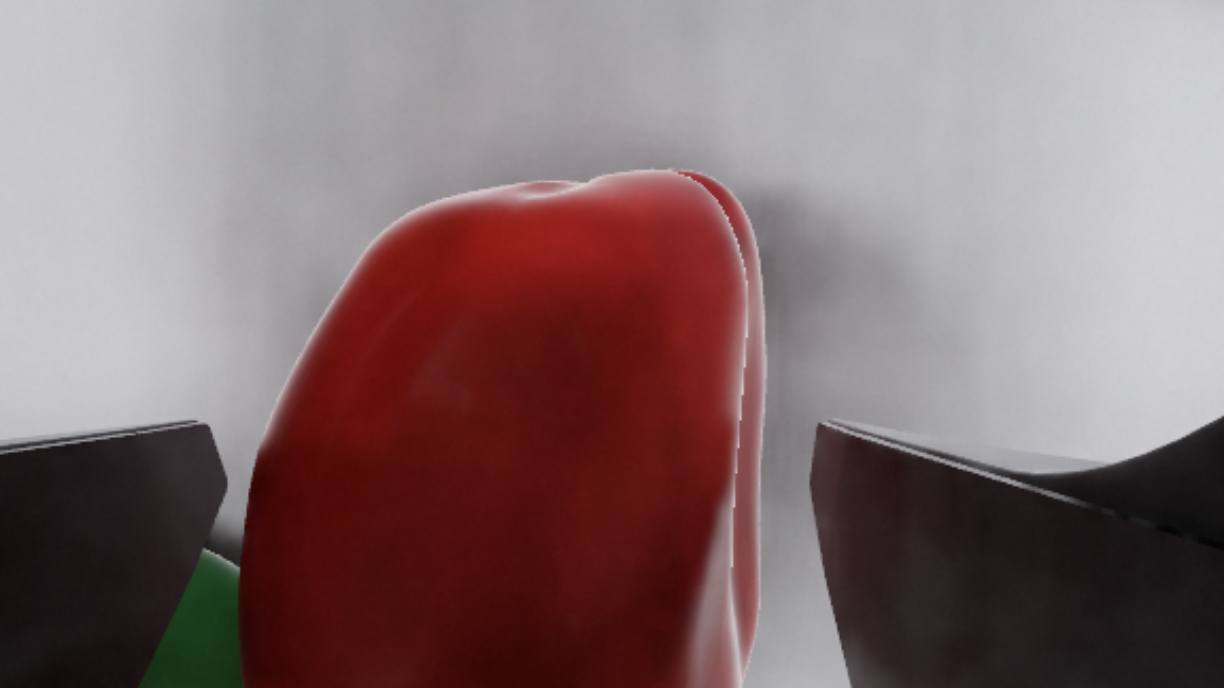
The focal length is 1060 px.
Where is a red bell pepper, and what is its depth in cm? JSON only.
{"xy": [583, 508], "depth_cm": 10.6}
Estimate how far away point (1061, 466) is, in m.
0.074
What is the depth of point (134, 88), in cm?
15.8
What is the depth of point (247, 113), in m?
0.157
